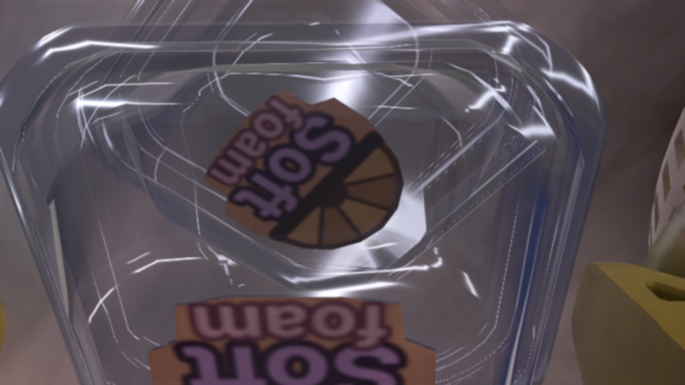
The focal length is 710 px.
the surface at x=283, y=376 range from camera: 84mm
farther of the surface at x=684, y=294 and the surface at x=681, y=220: the surface at x=681, y=220
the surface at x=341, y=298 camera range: 76mm
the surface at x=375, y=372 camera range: 83mm
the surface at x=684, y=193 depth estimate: 137mm
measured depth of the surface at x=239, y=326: 78mm
